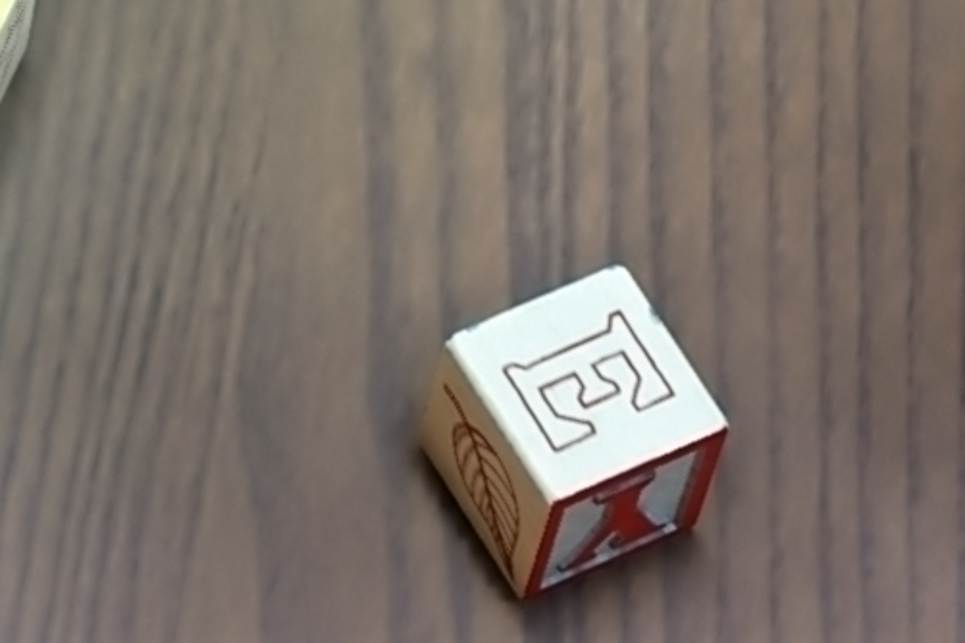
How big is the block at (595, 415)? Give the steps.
Actual size ~ 4.0 cm
Endpoints: (458, 503), (685, 359)
Apparent size = sqrt((685 - 458)**2 + (503 - 359)**2) = 269 px
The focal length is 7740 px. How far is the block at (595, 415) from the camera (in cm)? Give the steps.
Depth = focal length * actual size / apparent size = 7740 * 4.0 / 269 = 115.1 cm
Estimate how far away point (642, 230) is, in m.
1.140
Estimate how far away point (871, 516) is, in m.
1.116
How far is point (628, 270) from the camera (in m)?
1.136
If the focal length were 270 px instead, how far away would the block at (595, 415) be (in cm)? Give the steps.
Depth = focal length * actual size / apparent size = 270 * 4.0 / 269 = 4.0 cm
